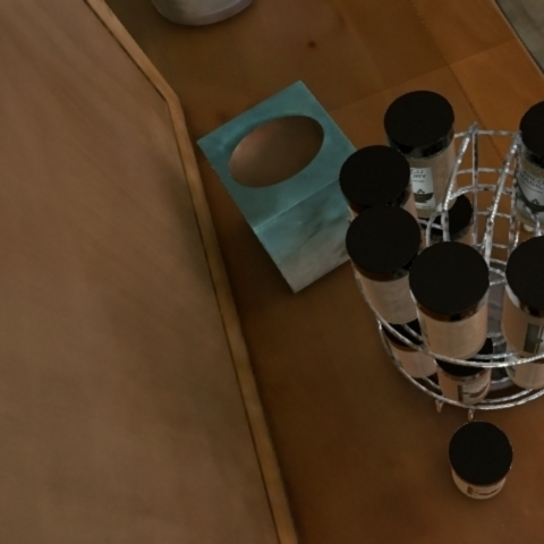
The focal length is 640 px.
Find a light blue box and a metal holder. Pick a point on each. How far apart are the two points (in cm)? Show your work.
Light blue box: pixel (290, 192), depth: about 52.4 cm
Metal holder: pixel (495, 297), depth: about 58.4 cm
Difference across the image: about 20.2 cm
Depth difference = 58.4 - 52.4 = 6.0 cm
Total distance = sqrt(difference across the image^2 + depth difference^2) = sqrt(20.2^2 + 6.0^2) = 21.1 cm
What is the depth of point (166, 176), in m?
0.598
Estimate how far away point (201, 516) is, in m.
0.388
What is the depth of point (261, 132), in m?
0.597
